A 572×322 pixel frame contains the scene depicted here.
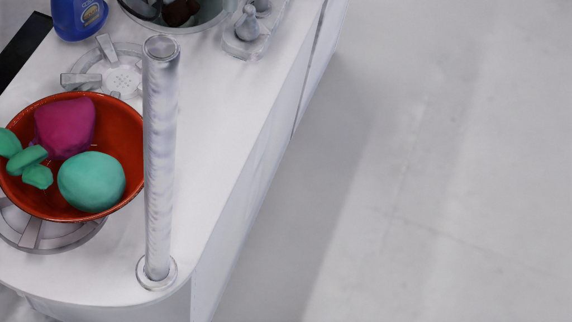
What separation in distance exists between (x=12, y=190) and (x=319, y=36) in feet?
1.911

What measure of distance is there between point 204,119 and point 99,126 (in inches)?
5.22

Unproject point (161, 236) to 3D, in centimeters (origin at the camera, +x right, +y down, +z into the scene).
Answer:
(-11.5, 6.9, 64.9)

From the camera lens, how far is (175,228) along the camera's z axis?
0.774 m

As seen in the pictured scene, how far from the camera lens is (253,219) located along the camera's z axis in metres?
1.245

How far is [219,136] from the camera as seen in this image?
84.5cm

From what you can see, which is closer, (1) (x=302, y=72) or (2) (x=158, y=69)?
(2) (x=158, y=69)

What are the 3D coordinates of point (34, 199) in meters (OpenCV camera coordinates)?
(-0.260, 0.040, 0.727)

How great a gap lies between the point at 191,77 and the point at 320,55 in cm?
45.2

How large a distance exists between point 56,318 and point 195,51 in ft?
1.711

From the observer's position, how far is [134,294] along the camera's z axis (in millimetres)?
729

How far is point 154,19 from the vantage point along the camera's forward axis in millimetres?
807

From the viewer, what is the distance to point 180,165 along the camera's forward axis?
81.7 centimetres

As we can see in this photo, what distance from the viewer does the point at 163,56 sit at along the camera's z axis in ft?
1.470

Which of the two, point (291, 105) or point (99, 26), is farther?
point (291, 105)

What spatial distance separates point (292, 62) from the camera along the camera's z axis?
0.920m

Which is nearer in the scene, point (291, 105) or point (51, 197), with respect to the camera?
point (51, 197)
